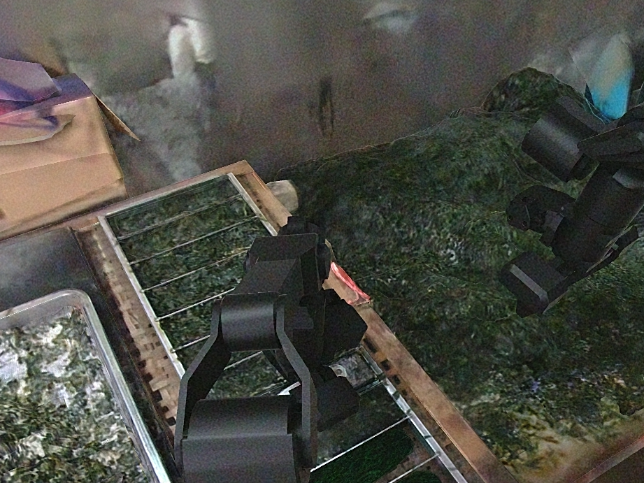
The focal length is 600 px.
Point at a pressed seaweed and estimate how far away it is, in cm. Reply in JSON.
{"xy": [130, 226], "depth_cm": 101.0}
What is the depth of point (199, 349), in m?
0.854
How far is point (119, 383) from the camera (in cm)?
76.1
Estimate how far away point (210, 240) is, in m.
0.986
